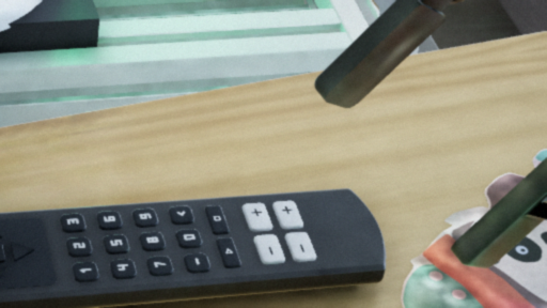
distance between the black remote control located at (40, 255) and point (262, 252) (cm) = 6.7
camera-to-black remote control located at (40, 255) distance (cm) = 53.9
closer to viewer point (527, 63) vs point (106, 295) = point (106, 295)
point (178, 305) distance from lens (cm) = 54.7
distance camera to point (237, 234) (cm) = 55.8
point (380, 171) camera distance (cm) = 61.0
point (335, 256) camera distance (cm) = 55.6
